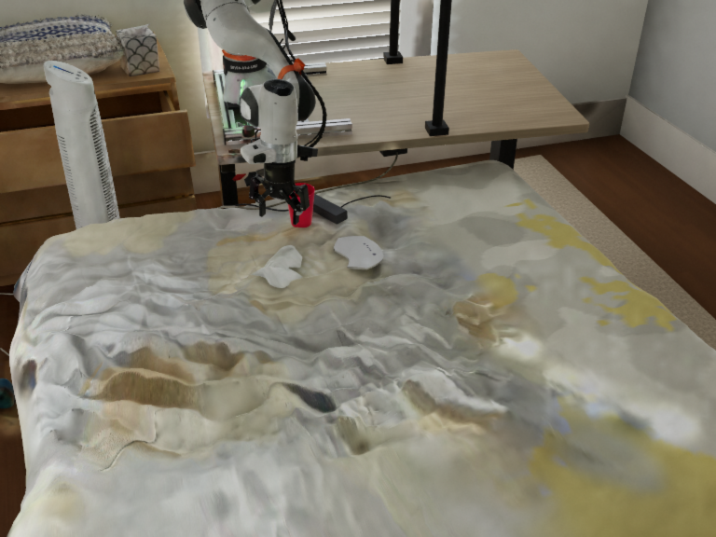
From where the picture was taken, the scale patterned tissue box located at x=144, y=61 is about 2.91 m away.
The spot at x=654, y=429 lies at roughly 1.67 m from the camera.
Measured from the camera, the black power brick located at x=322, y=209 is 2.30 m away.
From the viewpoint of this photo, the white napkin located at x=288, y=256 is 2.13 m away.
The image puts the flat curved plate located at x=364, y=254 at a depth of 2.17 m.
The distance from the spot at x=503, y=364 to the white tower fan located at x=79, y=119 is 1.43 m.
